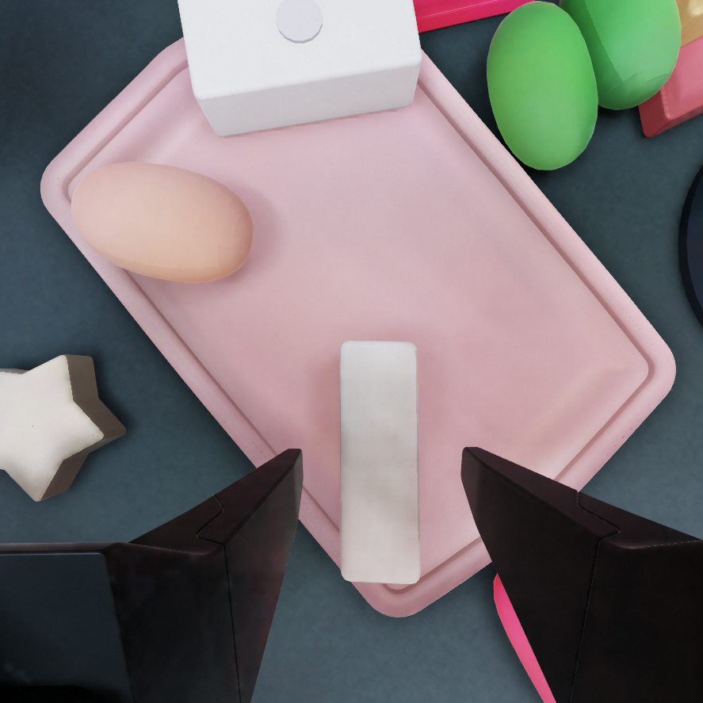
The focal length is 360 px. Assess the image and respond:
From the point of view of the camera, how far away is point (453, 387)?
0.14 meters

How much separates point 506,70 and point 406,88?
0.118 ft

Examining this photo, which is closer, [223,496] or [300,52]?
[223,496]

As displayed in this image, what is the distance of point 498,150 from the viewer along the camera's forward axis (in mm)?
142

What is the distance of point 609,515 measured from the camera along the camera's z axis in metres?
0.06

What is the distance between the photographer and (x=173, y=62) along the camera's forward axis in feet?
0.47

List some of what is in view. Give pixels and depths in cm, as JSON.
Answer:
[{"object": "peach egg", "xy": [212, 220], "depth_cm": 11.5}, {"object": "green ellipsoid", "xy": [556, 92], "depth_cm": 12.7}, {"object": "white block", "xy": [277, 51], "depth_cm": 12.5}, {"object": "white star", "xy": [18, 420], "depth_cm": 13.4}]

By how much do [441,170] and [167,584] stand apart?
0.505 feet

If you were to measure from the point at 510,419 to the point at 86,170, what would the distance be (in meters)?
0.19

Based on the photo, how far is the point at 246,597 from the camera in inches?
2.41

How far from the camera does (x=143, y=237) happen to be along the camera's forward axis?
0.11 m

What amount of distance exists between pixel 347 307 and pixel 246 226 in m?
0.04

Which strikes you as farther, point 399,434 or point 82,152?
point 82,152

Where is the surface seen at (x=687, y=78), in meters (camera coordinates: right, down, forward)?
(0.132, -0.106, 0.145)

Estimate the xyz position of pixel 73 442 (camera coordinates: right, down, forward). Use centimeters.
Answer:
(-10.2, 3.4, 13.4)

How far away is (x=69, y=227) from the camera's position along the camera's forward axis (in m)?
0.14

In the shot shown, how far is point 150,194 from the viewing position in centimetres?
11.2

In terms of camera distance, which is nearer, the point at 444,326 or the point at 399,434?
the point at 399,434
